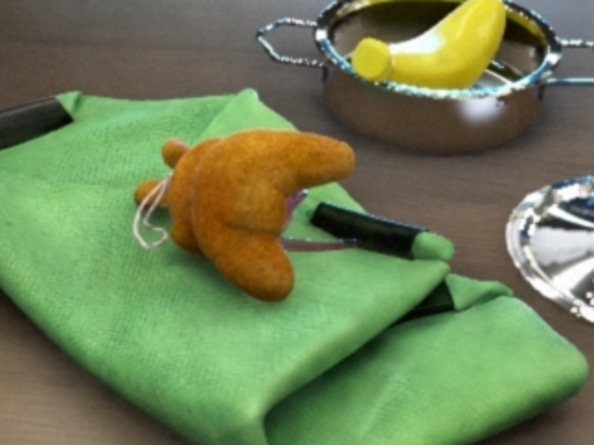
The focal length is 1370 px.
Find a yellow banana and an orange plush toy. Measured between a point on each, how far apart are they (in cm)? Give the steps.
Yellow banana: pixel (468, 45), depth ~ 56.3 cm
Orange plush toy: pixel (254, 170), depth ~ 41.9 cm
Gap in the image plane ~ 10.7 cm
Depth gap = 56.3 - 41.9 = 14.4 cm
Total distance = sqrt(gap in the image plane**2 + depth gap**2) = sqrt(10.7**2 + 14.4**2) = 17.9 cm
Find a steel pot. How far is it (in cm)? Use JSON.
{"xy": [501, 118], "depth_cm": 53.6}
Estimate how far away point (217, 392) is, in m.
0.38
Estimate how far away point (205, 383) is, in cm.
38.4
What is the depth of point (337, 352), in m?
0.40
